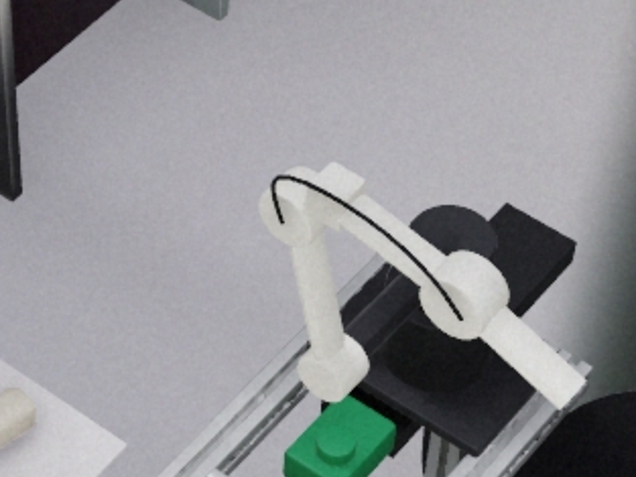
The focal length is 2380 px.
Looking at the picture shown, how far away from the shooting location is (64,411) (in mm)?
1743

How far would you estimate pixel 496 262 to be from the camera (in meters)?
1.955

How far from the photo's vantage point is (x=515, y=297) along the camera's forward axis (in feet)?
6.338

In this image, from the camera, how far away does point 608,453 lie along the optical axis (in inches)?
82.70

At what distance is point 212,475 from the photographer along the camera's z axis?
174.0 centimetres

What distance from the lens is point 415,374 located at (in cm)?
177.4

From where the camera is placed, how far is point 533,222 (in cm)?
198.7
